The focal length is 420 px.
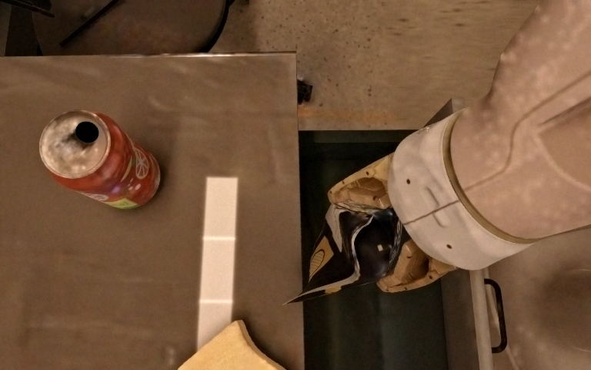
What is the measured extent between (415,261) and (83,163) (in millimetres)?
263

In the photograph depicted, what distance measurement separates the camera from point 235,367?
0.38 m

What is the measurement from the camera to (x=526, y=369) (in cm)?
104.6

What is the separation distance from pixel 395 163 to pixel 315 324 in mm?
439

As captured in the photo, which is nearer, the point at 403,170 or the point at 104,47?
the point at 403,170

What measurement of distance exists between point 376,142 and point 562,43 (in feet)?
1.48

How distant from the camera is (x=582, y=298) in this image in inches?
32.90

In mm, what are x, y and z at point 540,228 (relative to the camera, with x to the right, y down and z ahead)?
(116, 21, 198)

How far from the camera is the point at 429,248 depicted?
0.25 meters

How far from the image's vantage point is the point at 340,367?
61.8 centimetres

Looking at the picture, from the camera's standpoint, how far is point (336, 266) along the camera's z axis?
1.213 ft

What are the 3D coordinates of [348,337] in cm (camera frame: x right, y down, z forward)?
(7.9, 22.9, 62.8)

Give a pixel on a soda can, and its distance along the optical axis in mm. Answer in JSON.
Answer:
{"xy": [108, 157], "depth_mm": 322}

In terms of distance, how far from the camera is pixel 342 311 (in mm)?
635

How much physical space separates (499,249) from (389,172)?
78 millimetres

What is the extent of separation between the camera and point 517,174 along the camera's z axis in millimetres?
182

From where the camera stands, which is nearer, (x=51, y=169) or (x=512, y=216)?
(x=512, y=216)

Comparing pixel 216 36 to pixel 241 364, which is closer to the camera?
pixel 241 364
